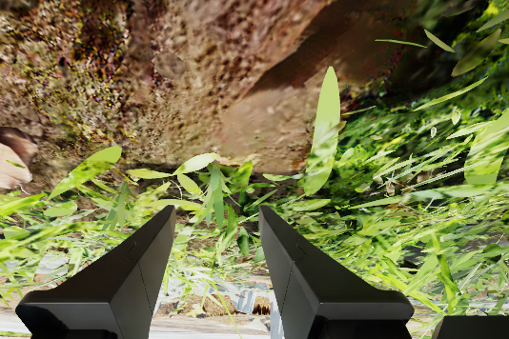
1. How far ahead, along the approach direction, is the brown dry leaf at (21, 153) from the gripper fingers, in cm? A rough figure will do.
Something like 3 cm.
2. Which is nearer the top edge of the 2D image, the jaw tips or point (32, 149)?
Point (32, 149) is nearer the top of the 2D image than the jaw tips.
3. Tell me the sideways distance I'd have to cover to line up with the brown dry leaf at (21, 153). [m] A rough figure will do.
From here, 0.12 m left.
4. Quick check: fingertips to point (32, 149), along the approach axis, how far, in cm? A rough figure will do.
Around 3 cm forward.
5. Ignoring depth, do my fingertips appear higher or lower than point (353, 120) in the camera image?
The fingertips are lower in the camera image.
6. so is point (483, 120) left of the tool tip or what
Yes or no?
No.
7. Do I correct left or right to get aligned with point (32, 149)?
The answer is left.
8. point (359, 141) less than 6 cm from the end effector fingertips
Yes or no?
No.
